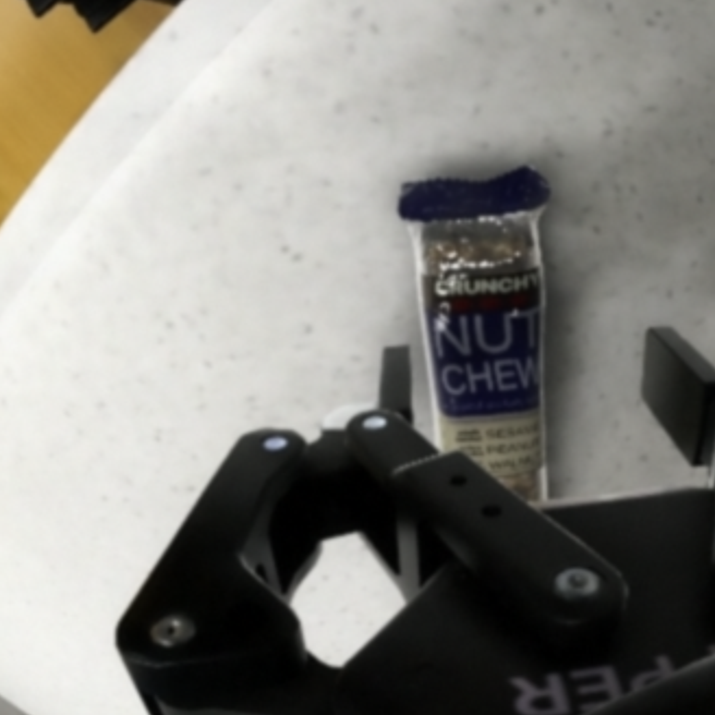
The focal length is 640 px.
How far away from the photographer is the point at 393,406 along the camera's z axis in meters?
0.13

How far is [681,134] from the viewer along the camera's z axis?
16.4 centimetres

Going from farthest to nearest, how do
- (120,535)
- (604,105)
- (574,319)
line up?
(120,535), (574,319), (604,105)

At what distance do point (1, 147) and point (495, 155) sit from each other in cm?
114.5

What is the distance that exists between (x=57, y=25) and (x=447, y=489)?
1.14 metres

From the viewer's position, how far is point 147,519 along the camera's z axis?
24.2 centimetres

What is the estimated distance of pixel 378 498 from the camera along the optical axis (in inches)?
4.74

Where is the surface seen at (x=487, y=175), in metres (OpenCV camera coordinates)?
(0.037, -0.052, 0.174)

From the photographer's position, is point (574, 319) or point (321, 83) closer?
point (321, 83)

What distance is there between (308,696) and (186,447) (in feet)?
0.52

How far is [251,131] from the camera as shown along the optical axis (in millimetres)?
173

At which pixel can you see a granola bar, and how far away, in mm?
[487,395], 183 mm

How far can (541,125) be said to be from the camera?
0.17 m

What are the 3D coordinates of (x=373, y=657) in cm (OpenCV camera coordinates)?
(0.2, 3.7, 7.3)

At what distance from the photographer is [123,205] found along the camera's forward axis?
18.6cm

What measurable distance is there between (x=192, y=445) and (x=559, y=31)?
0.18 m

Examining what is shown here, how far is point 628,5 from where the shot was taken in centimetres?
14.9
